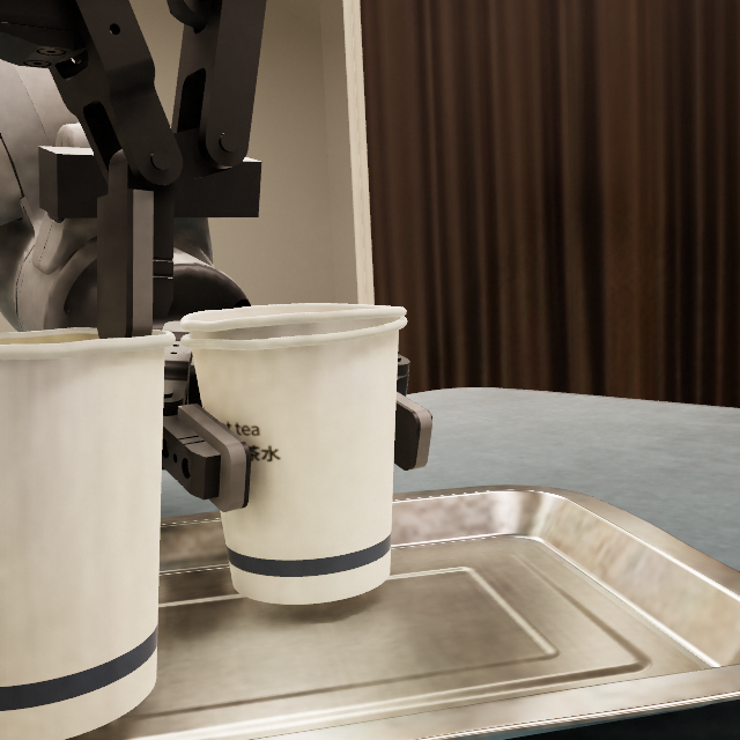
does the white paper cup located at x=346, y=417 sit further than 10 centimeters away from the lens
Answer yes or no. Yes
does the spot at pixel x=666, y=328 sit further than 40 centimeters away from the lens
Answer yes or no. Yes
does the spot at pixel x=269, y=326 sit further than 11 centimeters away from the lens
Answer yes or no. Yes
